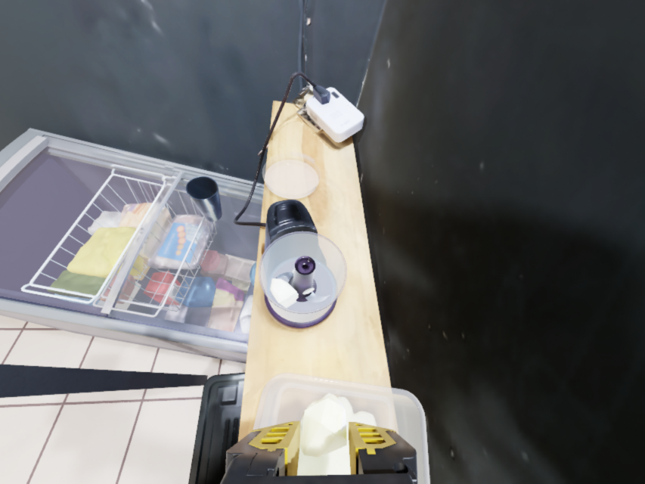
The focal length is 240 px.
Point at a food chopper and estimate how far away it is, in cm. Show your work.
Pixel: (280, 240)
Opposite edges: (302, 204), (302, 330)
Size in pixels = 330 - 204 = 126 px
Physical size ≈ 16.4 cm
Distance from the camera = focal length × physical size / size in pixels = 240 × 16.4 / 126 = 31.2 cm
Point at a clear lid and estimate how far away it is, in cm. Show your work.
Pixel: (289, 184)
Opposite edges: (262, 175), (320, 175)
Size in pixels = 320 - 262 = 58 px
Physical size ≈ 11.1 cm
Distance from the camera = focal length × physical size / size in pixels = 240 × 11.1 / 58 = 45.9 cm
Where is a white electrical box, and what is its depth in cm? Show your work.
Pixel: (340, 110)
Opposite edges: (321, 127), (348, 100)
Size in pixels = √((348 - 321)² + (127 - 100)²) = 38 px
Physical size ≈ 8.1 cm
Distance from the camera = focal length × physical size / size in pixels = 240 × 8.1 / 38 = 51.2 cm
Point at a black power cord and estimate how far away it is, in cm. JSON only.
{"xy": [324, 95], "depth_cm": 47.5}
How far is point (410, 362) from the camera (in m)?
0.298
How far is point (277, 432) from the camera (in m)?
0.131
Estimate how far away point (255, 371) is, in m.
0.299
